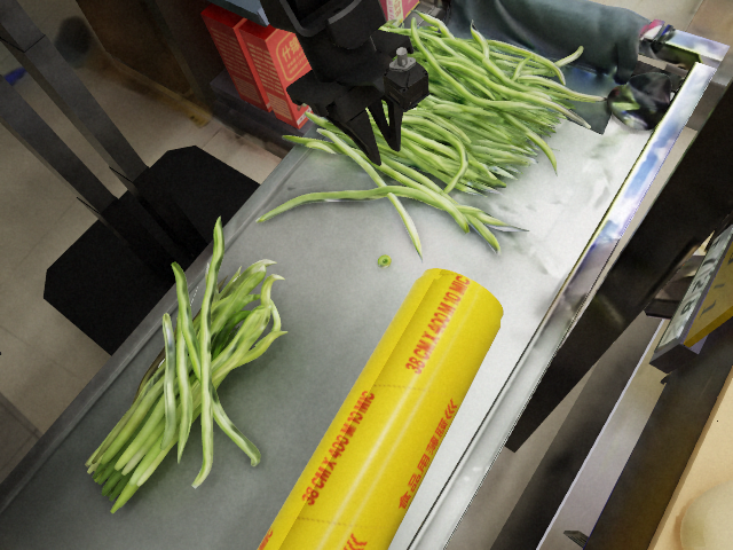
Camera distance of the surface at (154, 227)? About 154.0 centimeters
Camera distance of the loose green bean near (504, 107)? About 60.7 centimeters
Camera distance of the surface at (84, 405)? About 57.2 centimeters
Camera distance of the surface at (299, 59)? About 163.0 centimeters
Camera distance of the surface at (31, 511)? About 52.8 centimeters
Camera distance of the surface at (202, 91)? About 191.2 centimeters
